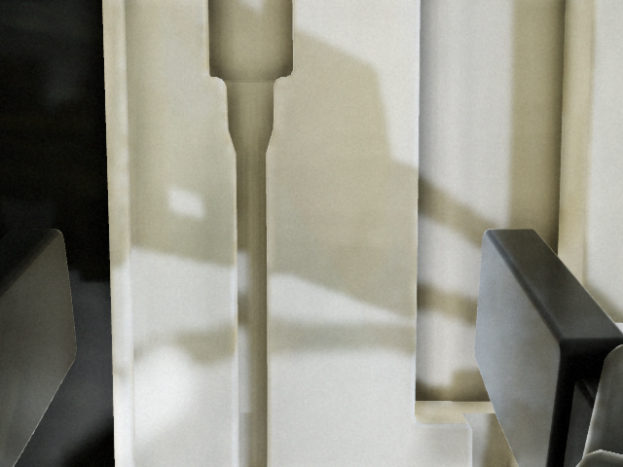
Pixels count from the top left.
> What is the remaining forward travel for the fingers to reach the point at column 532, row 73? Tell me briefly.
24 mm forward.
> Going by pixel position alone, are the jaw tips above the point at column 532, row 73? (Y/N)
N.
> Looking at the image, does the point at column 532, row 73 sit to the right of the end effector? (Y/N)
Y
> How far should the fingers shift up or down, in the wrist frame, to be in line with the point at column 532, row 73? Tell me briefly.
29 mm up in the wrist view.
